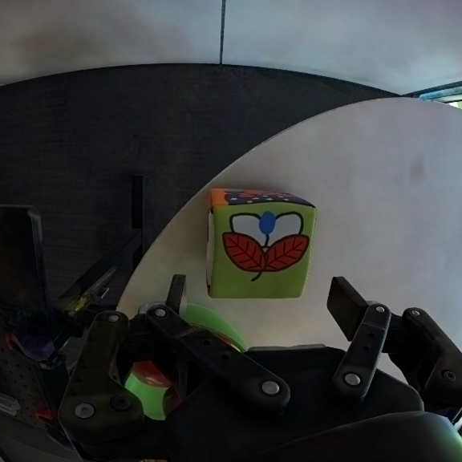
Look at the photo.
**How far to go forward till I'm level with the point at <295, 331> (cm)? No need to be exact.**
12 cm more.

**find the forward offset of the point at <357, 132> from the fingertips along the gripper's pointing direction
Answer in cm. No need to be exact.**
Approx. 12 cm.

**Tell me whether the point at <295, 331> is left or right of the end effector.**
Right!

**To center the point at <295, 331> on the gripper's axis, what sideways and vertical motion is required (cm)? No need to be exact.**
Move the gripper 7 cm right and 13 cm down.

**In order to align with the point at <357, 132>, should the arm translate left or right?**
right

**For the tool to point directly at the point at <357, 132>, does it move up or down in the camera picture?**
I'd say up.

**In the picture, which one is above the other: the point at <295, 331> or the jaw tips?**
In the picture, the jaw tips are above the point at <295, 331>.

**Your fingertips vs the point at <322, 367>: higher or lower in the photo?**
The fingertips are higher in the photo.

